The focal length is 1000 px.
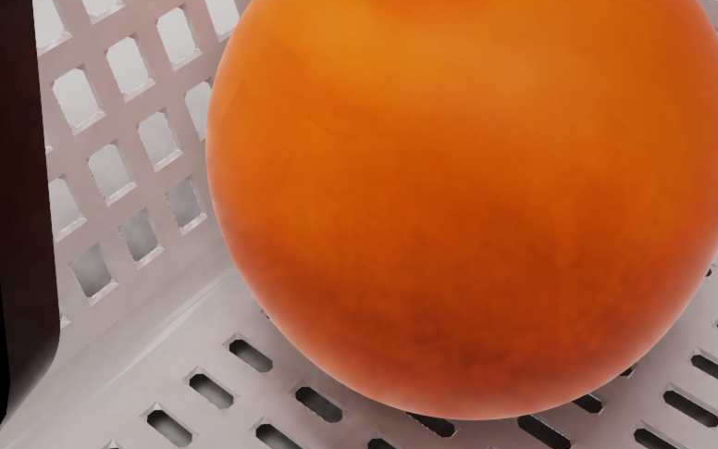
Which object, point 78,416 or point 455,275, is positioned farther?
point 78,416

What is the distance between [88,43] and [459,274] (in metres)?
0.073

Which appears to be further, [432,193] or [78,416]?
[78,416]

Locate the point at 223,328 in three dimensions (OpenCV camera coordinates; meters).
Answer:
(-0.024, 0.019, 0.178)

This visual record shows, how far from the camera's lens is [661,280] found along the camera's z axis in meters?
0.126

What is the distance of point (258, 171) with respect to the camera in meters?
0.128

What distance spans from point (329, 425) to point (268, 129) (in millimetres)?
59

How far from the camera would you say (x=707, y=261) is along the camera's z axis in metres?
0.135

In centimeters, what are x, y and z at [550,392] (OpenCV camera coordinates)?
(2.6, 2.3, 13.4)

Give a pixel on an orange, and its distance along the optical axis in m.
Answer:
[551, 234], 0.117 m

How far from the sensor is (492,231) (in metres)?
0.116

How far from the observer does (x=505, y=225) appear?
116mm

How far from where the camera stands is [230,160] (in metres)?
0.133

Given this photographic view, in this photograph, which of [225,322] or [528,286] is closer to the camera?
[528,286]

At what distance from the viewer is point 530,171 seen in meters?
0.115

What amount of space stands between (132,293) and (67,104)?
0.077m

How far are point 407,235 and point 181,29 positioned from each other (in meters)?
0.152

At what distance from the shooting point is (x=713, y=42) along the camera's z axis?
132 millimetres
